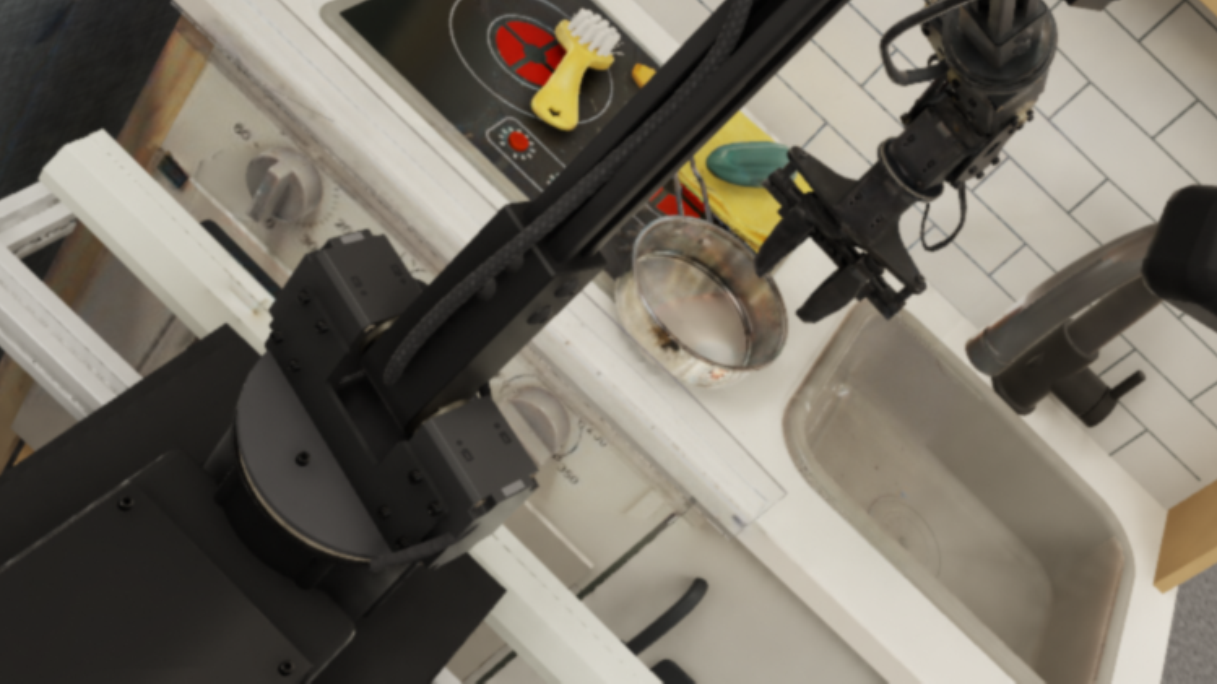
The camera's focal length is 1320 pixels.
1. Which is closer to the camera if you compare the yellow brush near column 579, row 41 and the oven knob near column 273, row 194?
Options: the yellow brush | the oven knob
the oven knob
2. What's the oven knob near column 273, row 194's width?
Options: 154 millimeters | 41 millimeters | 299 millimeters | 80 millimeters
41 millimeters
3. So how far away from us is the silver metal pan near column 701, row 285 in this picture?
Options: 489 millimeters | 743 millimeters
743 millimeters
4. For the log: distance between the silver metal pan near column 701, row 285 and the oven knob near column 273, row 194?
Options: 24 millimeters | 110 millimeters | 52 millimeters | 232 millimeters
232 millimeters
